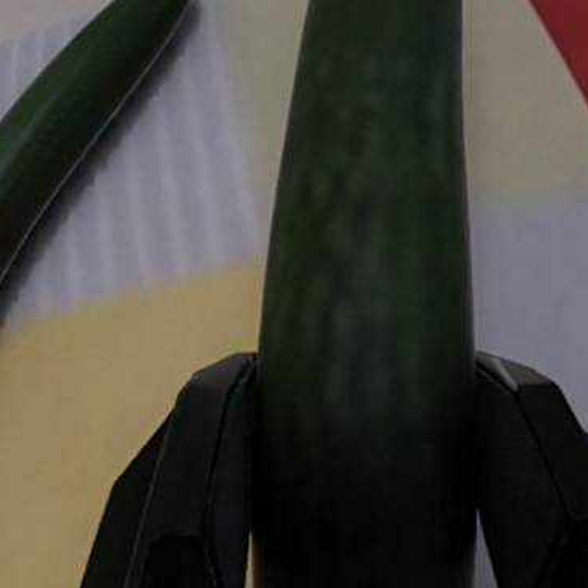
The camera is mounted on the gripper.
Prompt: Estimate the real-world distance between the surface at x=173, y=374 and the green cucumber seen at x=393, y=422. Answer in centimetres. No need to be exact.
Response: 11 cm.

Prompt: If I'm looking through this camera, how far away is the green cucumber seen at x=393, y=422 (centimetres)? No need to be exact.
Response: 8 cm.

Prompt: Can you measure the surface at x=4, y=123 to the surface at x=240, y=89 (centimetres)? No need to be exact.
Response: 9 cm.

Prompt: Would you say the surface at x=240, y=89 sits under 34 cm away from the camera? Answer yes or no.
Response: Yes.

Prompt: Which sits closer to the camera, the surface at x=105, y=384 or the surface at x=290, y=36, in this frame?
Response: The surface at x=105, y=384.

Prompt: distance camera the surface at x=173, y=374
Answer in centimetres. No need to be exact.
Response: 18 cm.

Prompt: How long would a straight line from the surface at x=437, y=276 to the surface at x=76, y=128 be (centimetres)? No need to be exact.
Response: 15 cm.

